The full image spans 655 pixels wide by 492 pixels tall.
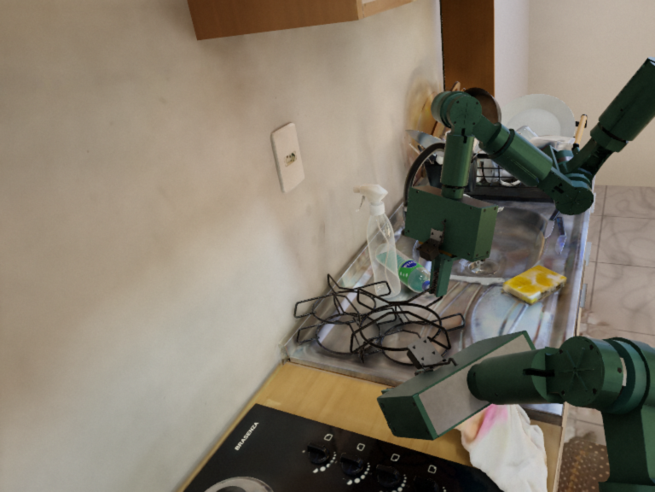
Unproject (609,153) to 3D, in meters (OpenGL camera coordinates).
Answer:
(0.481, 0.158, -0.878)

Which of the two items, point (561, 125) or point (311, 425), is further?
point (561, 125)

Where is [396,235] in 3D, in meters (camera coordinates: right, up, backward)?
(0.191, 0.030, -1.431)

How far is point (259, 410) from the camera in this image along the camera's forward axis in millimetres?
912

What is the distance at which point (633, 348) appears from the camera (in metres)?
0.38

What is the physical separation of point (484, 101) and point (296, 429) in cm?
118.6

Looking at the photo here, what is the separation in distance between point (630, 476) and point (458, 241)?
0.49m

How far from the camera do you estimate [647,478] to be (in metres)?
0.35

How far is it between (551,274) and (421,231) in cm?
40.9

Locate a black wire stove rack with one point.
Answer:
[370, 342]

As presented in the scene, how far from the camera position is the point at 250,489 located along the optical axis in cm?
75.1

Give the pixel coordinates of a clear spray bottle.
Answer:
(377, 245)

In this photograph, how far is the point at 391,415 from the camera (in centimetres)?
53.1

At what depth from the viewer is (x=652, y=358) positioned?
0.37 meters

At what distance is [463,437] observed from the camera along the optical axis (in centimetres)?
75.9

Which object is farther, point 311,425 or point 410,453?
point 311,425

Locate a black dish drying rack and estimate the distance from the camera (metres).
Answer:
(472, 181), 1.499 metres

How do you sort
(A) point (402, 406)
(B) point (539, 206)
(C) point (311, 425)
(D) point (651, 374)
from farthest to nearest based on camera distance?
(B) point (539, 206)
(C) point (311, 425)
(A) point (402, 406)
(D) point (651, 374)

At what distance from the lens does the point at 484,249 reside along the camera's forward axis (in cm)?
81.4

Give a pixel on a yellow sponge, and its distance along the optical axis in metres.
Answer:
(535, 284), 1.089 metres

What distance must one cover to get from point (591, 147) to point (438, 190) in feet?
0.90
